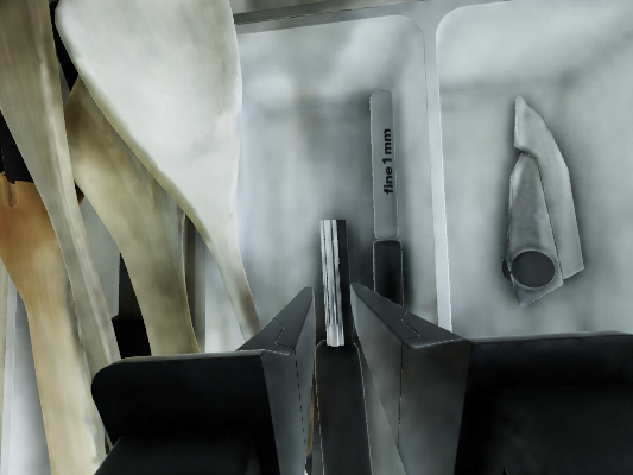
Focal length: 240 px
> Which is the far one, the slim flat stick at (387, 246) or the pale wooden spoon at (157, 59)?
the slim flat stick
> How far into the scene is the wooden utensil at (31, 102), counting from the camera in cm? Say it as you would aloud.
nine centimetres
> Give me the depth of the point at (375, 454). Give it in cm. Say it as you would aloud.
thirteen centimetres
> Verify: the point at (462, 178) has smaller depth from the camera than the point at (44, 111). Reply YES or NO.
NO
